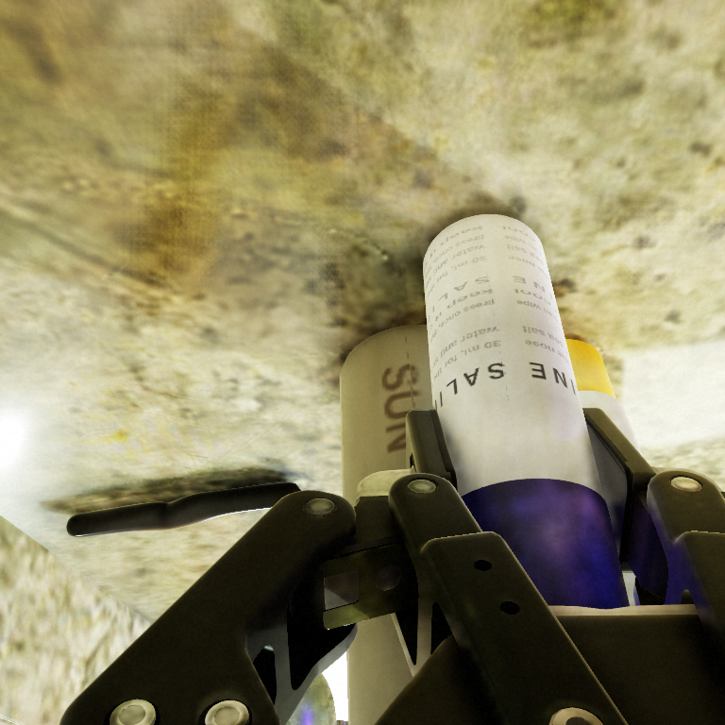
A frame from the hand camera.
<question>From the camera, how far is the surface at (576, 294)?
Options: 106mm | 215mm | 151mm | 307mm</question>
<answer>215mm</answer>
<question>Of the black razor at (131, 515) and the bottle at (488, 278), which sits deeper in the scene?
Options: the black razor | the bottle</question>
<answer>the black razor</answer>
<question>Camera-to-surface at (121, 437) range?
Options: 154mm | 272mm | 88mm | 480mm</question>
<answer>272mm</answer>
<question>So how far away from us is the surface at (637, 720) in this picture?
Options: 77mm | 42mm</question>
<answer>77mm</answer>
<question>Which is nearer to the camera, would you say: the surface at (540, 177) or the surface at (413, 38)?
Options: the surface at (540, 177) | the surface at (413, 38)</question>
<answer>the surface at (413, 38)</answer>
